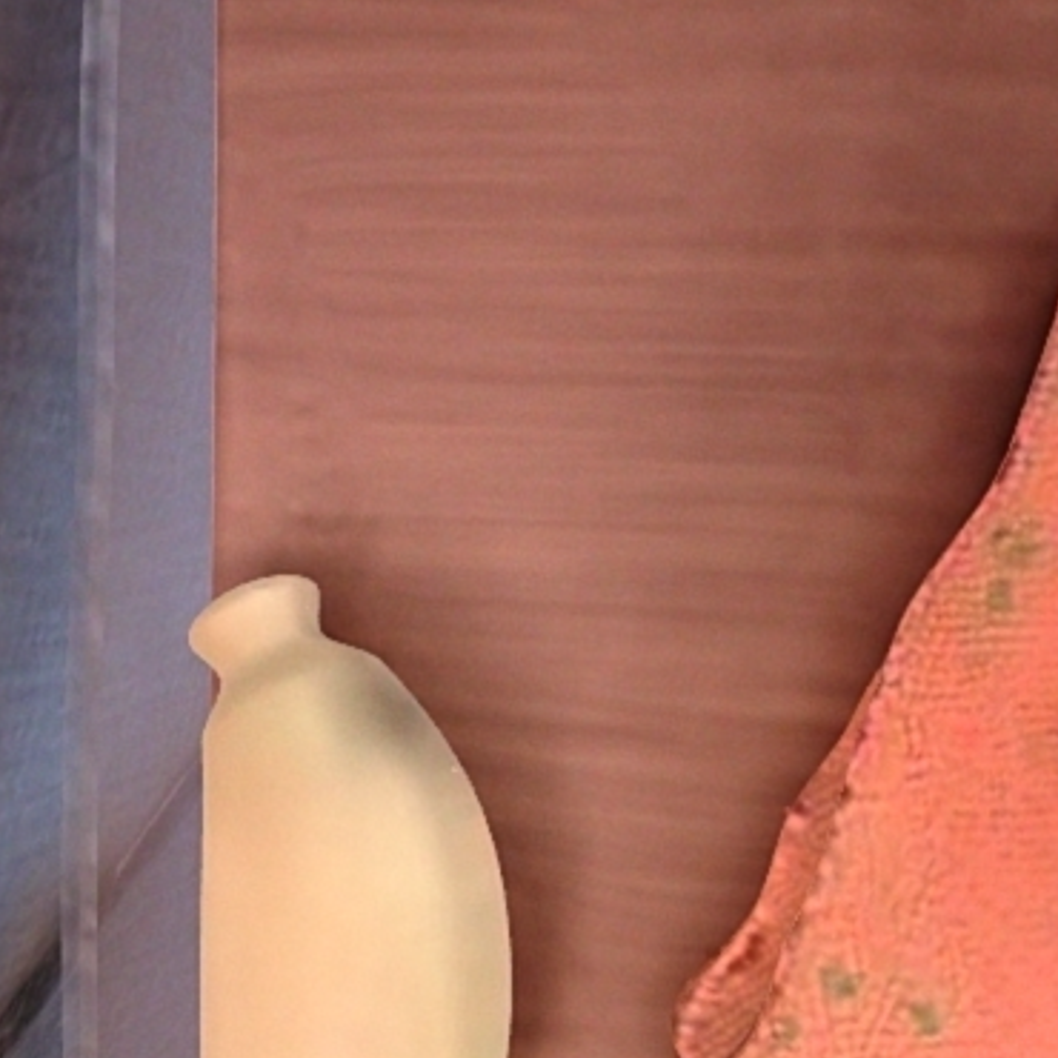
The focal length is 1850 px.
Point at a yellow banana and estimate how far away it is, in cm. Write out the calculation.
Location: (364, 939)
Edges: (203, 879), (500, 876)
Span in the image = √((500 − 203)² + (879 − 876)²) = 297 px
Actual span ≈ 3.1 cm
Distance = focal length × actual span ÷ span in the image = 1850 × 3.1 ÷ 297 = 19.3 cm
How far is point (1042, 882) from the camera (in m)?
0.194
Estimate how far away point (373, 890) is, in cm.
18.2
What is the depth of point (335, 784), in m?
0.184
